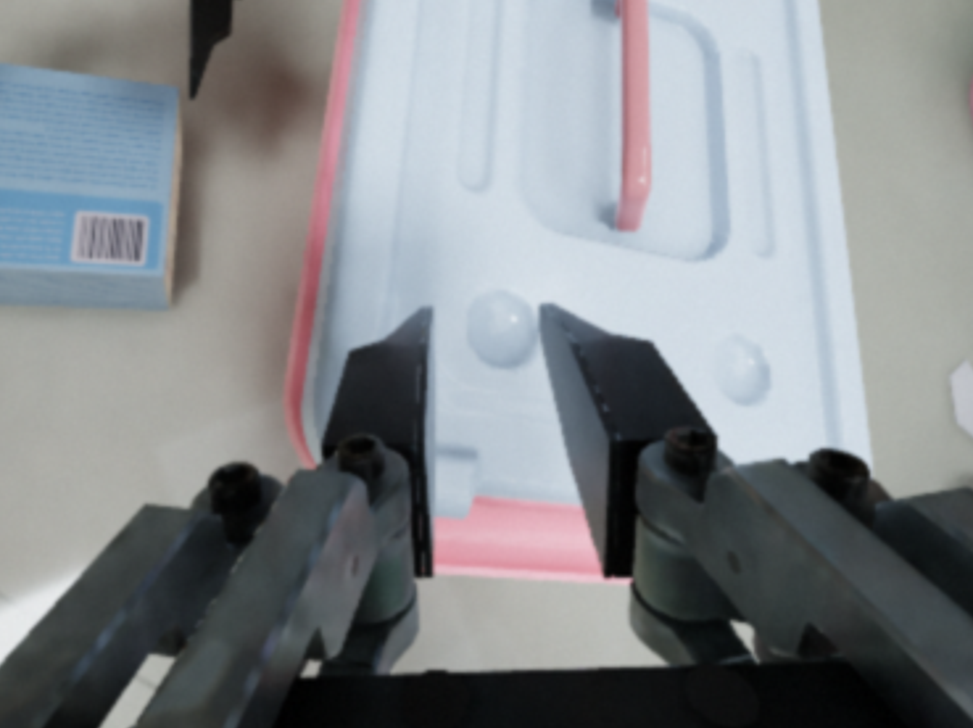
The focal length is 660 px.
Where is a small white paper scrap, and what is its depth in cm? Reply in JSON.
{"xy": [963, 383], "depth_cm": 50.3}
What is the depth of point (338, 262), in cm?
18.5
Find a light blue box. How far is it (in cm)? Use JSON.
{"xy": [61, 199], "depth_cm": 27.4}
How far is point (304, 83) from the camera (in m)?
0.401
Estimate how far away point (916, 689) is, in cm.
4.0
